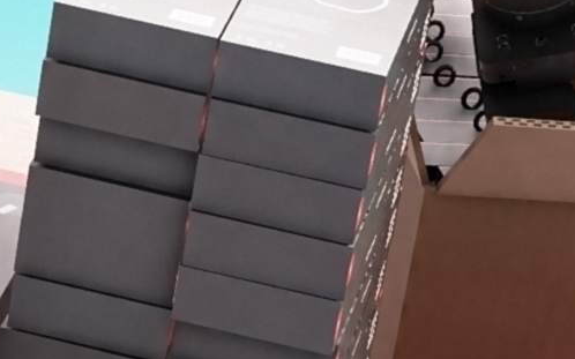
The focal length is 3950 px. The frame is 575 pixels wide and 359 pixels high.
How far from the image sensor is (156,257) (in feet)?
5.931

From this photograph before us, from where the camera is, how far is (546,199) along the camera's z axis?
2.054m

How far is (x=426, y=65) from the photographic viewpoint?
220.0cm

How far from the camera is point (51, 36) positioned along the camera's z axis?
1.772m

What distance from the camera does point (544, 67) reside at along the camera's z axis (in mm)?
1994

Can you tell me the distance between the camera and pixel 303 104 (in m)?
1.761

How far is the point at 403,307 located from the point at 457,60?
199 millimetres

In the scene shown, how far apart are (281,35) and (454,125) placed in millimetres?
376

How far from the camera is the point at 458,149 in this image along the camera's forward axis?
82.93 inches

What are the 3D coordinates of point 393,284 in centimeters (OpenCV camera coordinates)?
(5.6, 5.6, 209.1)

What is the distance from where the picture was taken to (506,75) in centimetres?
199.7

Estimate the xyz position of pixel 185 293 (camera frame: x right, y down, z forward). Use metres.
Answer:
(-0.046, 0.052, 1.801)

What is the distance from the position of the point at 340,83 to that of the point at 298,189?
5.4 cm

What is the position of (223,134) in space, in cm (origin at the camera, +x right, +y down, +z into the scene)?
(-2.9, -2.0, 177.0)

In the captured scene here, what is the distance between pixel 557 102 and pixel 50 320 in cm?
31.4

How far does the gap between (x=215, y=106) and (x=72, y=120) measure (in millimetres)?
67

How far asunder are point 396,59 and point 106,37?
0.131 metres

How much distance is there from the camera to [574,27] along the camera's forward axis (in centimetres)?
199.8
